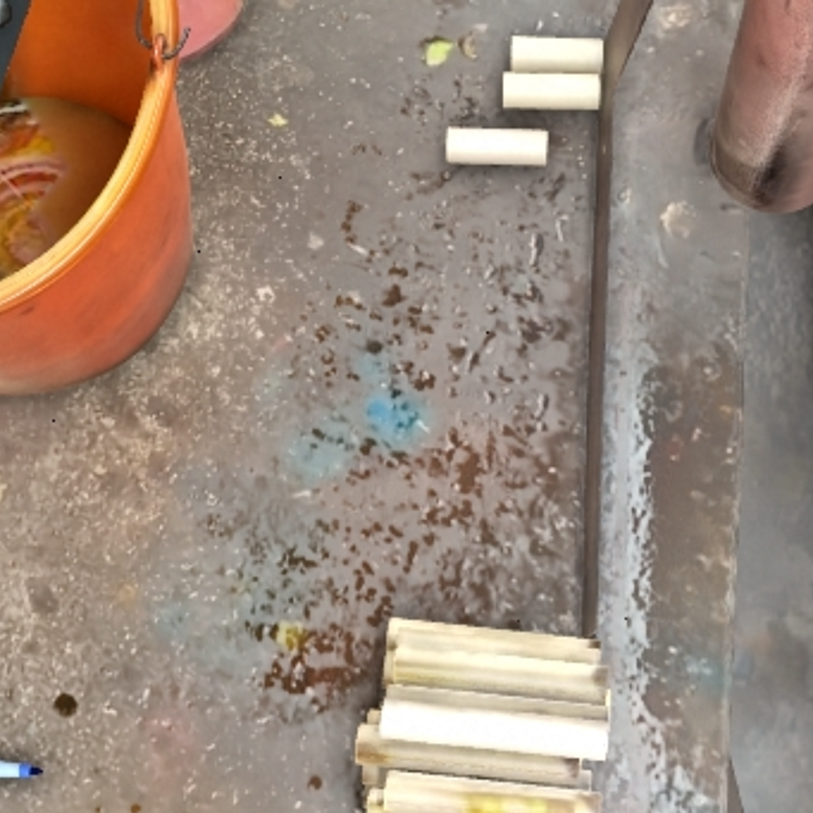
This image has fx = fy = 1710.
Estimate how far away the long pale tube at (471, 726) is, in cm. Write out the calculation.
Physical span: about 12.6 cm
Edges: (381, 717), (607, 741)
Span in the image = sqrt((607 - 381)^2 + (741 - 717)^2) = 227 px
Distance = focal length * physical span / span in the image = 1710 * 12.6 / 227 = 94.9 cm
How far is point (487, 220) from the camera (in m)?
1.100
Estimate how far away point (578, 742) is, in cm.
94.4
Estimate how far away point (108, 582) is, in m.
1.038
